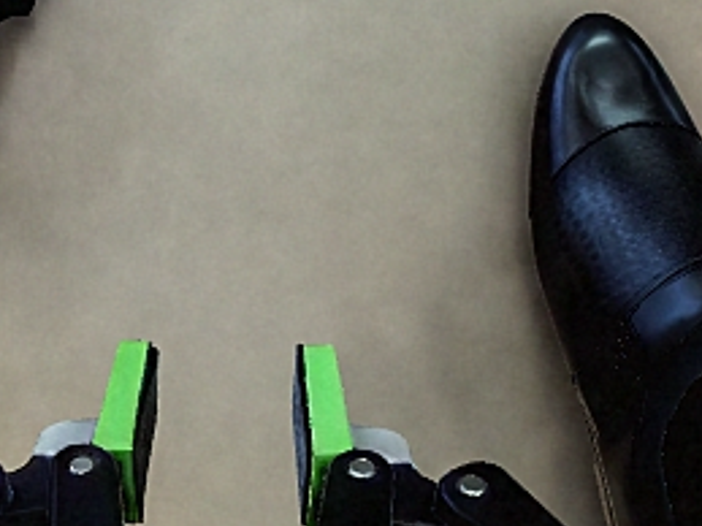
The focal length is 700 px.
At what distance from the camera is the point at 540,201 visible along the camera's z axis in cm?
31.1

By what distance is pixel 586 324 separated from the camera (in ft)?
0.93

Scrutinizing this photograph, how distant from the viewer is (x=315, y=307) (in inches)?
13.29

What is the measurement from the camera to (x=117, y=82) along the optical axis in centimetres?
35.1

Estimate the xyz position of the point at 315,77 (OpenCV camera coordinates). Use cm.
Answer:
(-1.7, -9.3, 34.4)

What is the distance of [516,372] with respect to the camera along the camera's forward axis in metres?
0.33

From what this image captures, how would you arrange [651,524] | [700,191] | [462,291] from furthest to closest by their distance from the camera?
[462,291], [700,191], [651,524]

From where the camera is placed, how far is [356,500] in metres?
0.11

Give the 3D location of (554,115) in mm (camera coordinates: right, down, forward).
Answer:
(93, -63, 305)

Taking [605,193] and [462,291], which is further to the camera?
[462,291]

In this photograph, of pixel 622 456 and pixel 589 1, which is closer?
pixel 622 456

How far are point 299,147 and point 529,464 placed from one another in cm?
19.3

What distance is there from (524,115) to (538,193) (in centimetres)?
4.8

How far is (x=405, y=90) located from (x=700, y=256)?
0.17m

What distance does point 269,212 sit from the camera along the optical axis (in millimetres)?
342

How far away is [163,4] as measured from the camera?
35.2 cm

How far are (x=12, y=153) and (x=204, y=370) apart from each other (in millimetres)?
161

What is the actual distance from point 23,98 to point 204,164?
116 mm

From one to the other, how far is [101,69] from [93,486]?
0.30 m

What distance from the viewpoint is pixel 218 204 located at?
34.3 centimetres

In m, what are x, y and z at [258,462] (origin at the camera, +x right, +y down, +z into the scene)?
(-0.042, 0.098, 0.335)

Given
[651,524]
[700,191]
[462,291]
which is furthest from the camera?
[462,291]
